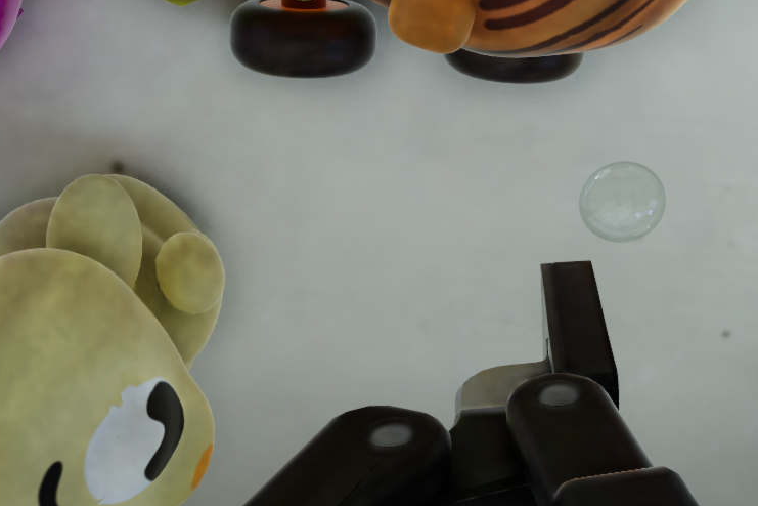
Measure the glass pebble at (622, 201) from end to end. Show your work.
Physical size ≈ 1.9 cm
Opposite edges: (579, 201), (665, 201)
Apparent size = 665 − 579 = 86 px
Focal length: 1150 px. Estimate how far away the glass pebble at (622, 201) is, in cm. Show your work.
Depth = focal length × physical size / apparent size = 1150 × 1.9 / 86 = 25.4 cm
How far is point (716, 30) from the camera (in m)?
0.251
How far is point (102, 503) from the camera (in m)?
0.178
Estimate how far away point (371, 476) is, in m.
0.112
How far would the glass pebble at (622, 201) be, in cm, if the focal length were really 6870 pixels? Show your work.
Depth = focal length × physical size / apparent size = 6870 × 1.9 / 86 = 151.8 cm
